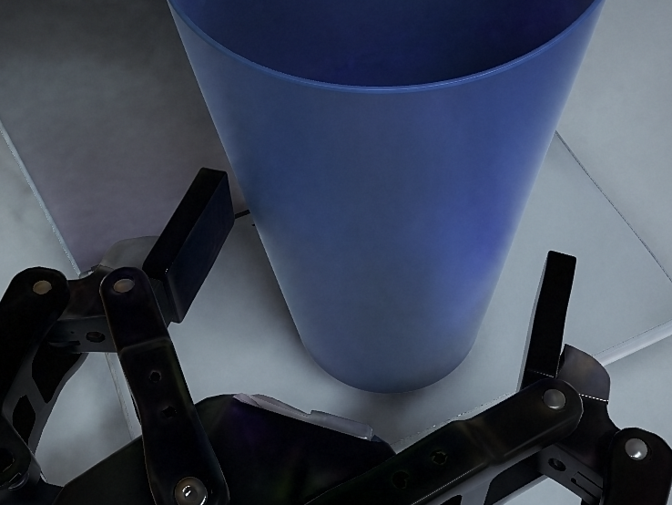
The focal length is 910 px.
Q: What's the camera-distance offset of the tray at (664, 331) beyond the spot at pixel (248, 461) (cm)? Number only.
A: 10.3
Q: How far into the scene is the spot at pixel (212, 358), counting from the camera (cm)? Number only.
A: 28.7
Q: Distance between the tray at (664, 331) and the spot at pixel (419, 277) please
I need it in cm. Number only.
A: 11.9
